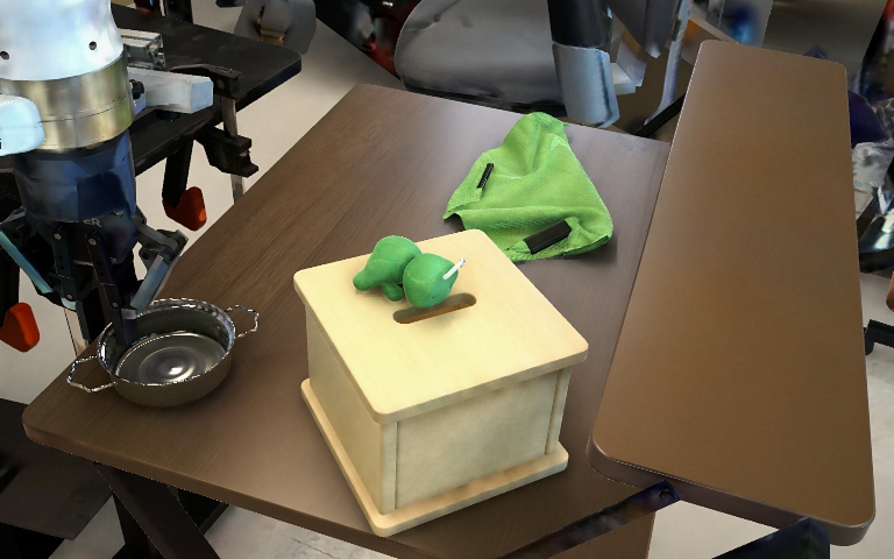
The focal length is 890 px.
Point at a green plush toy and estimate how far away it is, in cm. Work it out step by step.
Position in the image: (434, 280)
Edges: (367, 258), (451, 288)
Size in the image = √((451 − 367)² + (288 − 258)²) = 89 px
Physical size ≈ 5.9 cm
Distance = focal length × physical size / size in the image = 890 × 5.9 / 89 = 59.0 cm
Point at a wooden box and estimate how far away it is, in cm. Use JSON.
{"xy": [453, 409], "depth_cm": 54.9}
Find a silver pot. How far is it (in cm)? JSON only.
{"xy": [189, 367], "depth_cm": 68.9}
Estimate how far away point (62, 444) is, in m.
0.632
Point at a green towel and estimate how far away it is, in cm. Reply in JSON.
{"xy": [519, 216], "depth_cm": 85.3}
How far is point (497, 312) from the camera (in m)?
0.589
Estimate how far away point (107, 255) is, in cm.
62.3
